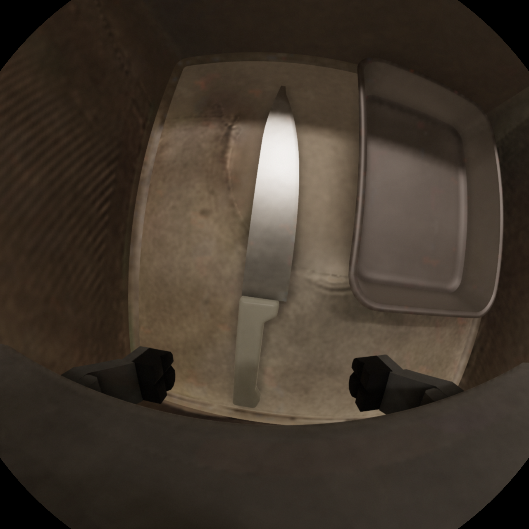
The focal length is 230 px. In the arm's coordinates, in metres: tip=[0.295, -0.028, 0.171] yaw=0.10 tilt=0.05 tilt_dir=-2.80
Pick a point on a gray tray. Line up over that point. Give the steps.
Gray tray: at (431, 259)
Spot straight below the gripper: (272, 306)
Gap right in the picture ≈ 0.172 m
Gap up in the picture ≈ 0.046 m
Picture right, in the arm's axes = (cos(yaw), sin(yaw)) = (cos(0.10), sin(0.10)) = (0.995, 0.100)
Picture up, in the arm's axes = (-sin(yaw), cos(yaw)) = (-0.100, 0.995)
Move = gap right * picture right + gap up * picture up = 0.172 * (0.995, 0.100) + 0.046 * (-0.100, 0.995) = (0.167, 0.063) m
Target = tip + move = (0.295, -0.028) + (0.167, 0.063) = (0.462, 0.035) m
Length of the move = sqrt(0.167^2 + 0.063^2) = 0.178 m
Already lined up (within 0.02 m)? 0.178 >= 0.02, so no
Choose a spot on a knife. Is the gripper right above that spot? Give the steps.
Knife: at (260, 260)
Spot straight below the gripper: (272, 306)
Gap right in the picture ≈ -0.012 m
Gap up in the picture ≈ 0.039 m
Picture right, in the arm's axes = (cos(yaw), sin(yaw)) = (cos(0.10), sin(0.10)) = (0.995, 0.100)
Picture up, in the arm's axes = (-sin(yaw), cos(yaw)) = (-0.100, 0.995)
Move = gap right * picture right + gap up * picture up = -0.012 * (0.995, 0.100) + 0.039 * (-0.100, 0.995) = (-0.016, 0.038) m
Target = tip + move = (0.295, -0.028) + (-0.016, 0.038) = (0.279, 0.010) m
Length of the move = sqrt((-0.016)^2 + 0.038^2) = 0.041 m
Lined up (within 0.02 m)? 0.041 >= 0.02, so no
